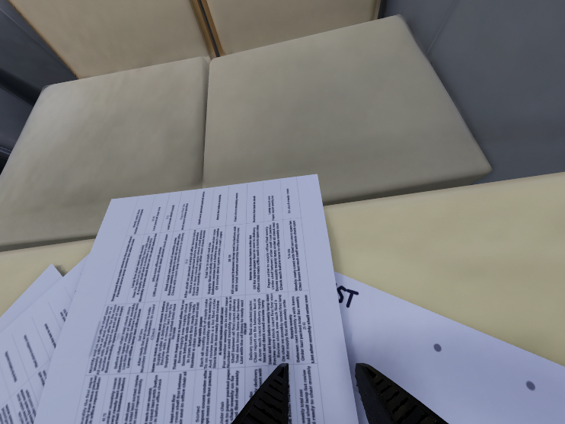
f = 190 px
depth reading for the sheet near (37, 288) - 16.6 cm
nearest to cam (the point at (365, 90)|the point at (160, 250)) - the point at (160, 250)
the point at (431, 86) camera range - 58.3 cm
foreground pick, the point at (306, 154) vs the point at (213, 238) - the point at (213, 238)
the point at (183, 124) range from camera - 66.3 cm
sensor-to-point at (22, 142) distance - 73.0 cm
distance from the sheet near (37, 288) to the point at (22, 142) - 101.3 cm
